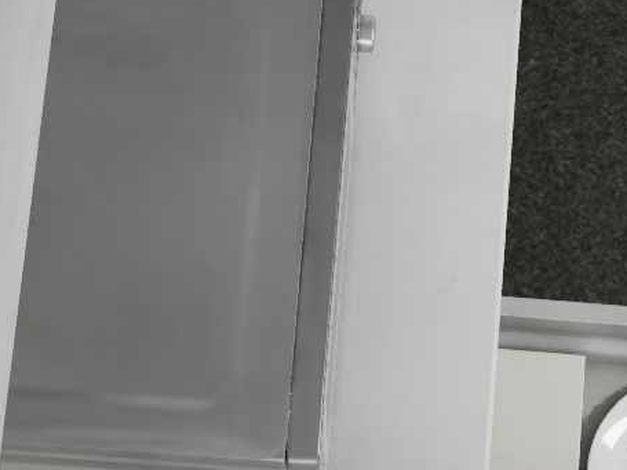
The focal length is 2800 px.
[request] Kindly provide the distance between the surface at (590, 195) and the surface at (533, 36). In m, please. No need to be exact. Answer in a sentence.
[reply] The real-world distance between the surface at (590, 195) and the surface at (533, 36) is approximately 0.2 m.
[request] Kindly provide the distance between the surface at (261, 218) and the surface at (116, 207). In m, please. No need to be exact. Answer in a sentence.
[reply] The real-world distance between the surface at (261, 218) and the surface at (116, 207) is approximately 0.1 m.
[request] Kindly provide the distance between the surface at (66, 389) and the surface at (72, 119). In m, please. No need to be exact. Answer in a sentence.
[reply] The real-world distance between the surface at (66, 389) and the surface at (72, 119) is approximately 0.2 m.
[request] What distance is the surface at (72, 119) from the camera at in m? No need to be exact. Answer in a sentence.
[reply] The surface at (72, 119) sits 2.0 m from the camera.
